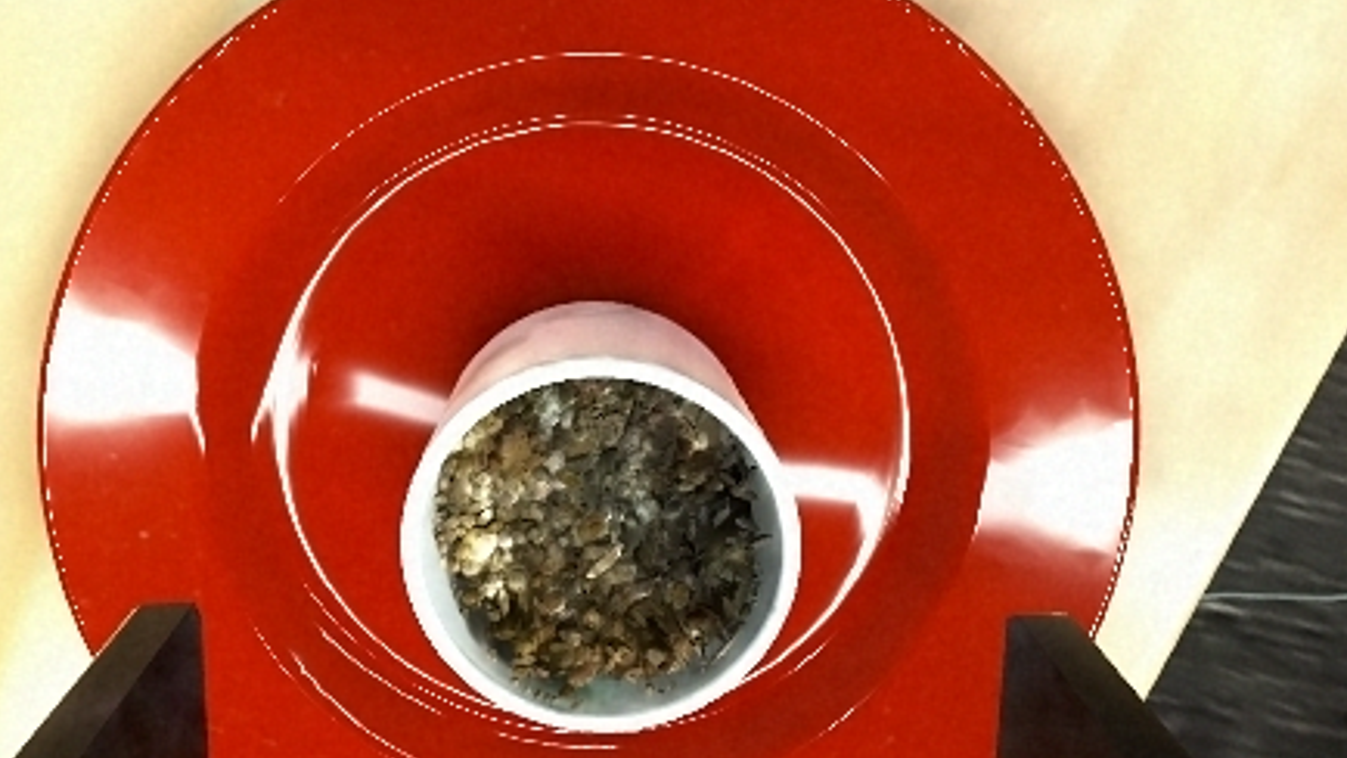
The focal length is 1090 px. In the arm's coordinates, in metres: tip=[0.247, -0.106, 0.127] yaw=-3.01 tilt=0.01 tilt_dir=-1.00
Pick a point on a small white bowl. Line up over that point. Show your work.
Small white bowl: at (535, 358)
Spot straight below the gripper: (597, 360)
Error right in the image ≈ -0.012 m
Error up in the image ≈ 0.005 m
Image right, in the arm's axes = (cos(yaw), sin(yaw)) = (cos(-3.01), sin(-3.01)) = (-0.991, -0.131)
Image up, in the arm's axes = (-sin(yaw), cos(yaw)) = (0.131, -0.991)
Move = error right × image right + error up × image up = -0.012 × (-0.991, -0.131) + 0.005 × (0.131, -0.991) = (0.013, -0.003) m
Target = tip + move = (0.247, -0.106) + (0.013, -0.003) = (0.260, -0.109) m
Distance to move = √(0.013² + (-0.003)²) = 0.013 m
Lined up to begin with (within 0.02 m)? 0.013 < 0.02, so yes
